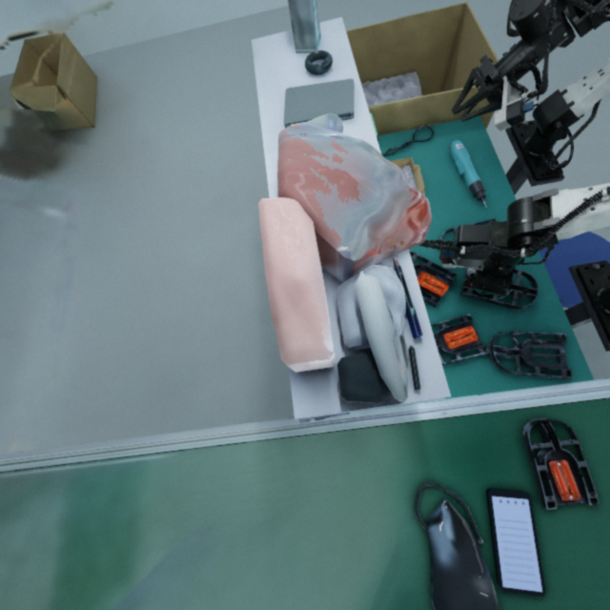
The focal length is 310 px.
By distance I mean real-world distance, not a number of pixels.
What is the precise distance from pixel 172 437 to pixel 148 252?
5.175ft

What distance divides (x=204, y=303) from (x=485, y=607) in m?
1.67

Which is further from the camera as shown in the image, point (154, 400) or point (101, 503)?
point (154, 400)

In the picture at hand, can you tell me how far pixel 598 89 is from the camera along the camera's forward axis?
67.4cm

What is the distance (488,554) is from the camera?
607mm

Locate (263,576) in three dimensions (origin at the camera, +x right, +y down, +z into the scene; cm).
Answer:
(-8.7, 57.1, 64.5)

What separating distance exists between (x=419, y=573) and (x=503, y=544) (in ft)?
0.57

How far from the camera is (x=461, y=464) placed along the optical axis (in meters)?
0.66

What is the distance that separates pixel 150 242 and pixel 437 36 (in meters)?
1.84

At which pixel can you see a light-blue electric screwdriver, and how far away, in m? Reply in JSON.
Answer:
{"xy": [457, 147], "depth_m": 0.877}

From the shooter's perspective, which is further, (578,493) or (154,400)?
(154,400)

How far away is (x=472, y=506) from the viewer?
2.083 feet

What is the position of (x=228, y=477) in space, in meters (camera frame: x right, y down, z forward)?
(-0.179, 0.405, 0.716)

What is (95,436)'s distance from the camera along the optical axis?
1.65m

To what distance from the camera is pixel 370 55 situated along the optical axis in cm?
110.2

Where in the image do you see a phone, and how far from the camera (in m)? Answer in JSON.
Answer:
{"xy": [508, 509], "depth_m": 0.615}

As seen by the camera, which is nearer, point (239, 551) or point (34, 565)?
point (239, 551)

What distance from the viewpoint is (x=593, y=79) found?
2.219 ft

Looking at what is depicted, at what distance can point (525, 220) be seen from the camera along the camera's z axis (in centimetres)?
48.1
